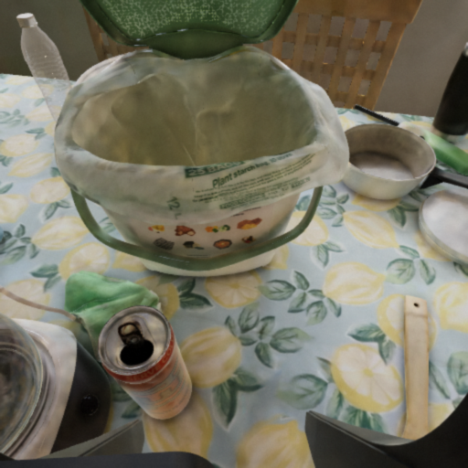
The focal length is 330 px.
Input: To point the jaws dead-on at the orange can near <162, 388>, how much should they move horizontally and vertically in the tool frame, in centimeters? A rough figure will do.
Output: 5 cm left, 9 cm down.
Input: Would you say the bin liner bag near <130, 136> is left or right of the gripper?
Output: Left.
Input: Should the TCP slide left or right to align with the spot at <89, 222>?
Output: Left.
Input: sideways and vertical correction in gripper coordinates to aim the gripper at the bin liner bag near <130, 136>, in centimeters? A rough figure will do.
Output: 12 cm left, 10 cm up.
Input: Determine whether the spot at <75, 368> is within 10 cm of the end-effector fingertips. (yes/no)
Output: No.
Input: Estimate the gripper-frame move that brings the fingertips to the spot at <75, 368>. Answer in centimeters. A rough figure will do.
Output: 16 cm left, 13 cm down, 17 cm forward.
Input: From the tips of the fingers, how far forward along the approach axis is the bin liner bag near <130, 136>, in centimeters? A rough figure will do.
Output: 34 cm.
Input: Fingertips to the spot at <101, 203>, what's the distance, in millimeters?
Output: 247 mm.
